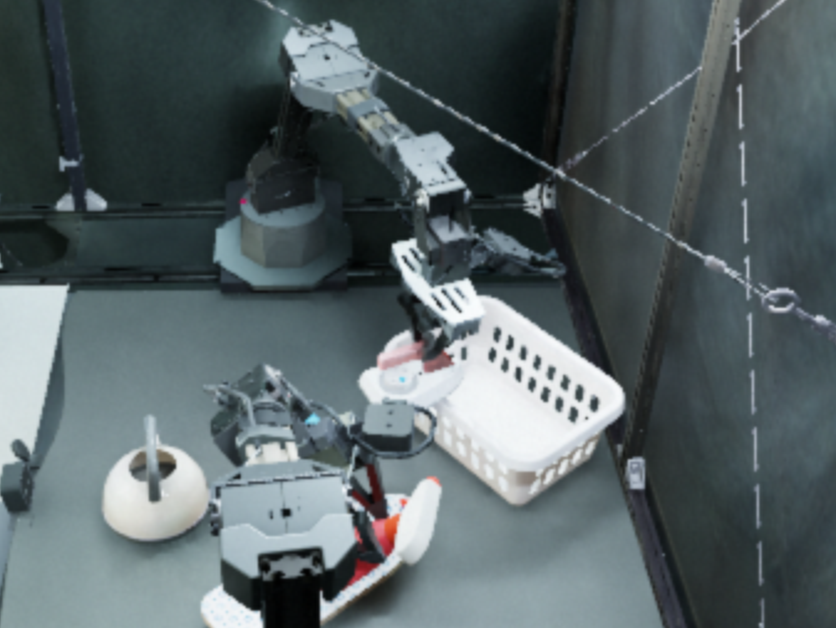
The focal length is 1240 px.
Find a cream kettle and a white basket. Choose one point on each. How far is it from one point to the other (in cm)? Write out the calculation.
Cream kettle: pixel (164, 497), depth ≈ 143.2 cm
White basket: pixel (519, 457), depth ≈ 144.2 cm
Gap across the image ≈ 41.2 cm
Depth gap = 144.2 - 143.2 = 1.0 cm
Distance = √(gap across the image² + depth gap²) = √(41.2² + 1.0²) = 41.2 cm
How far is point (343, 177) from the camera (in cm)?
201.7
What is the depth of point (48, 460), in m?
1.543
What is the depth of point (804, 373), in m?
1.068
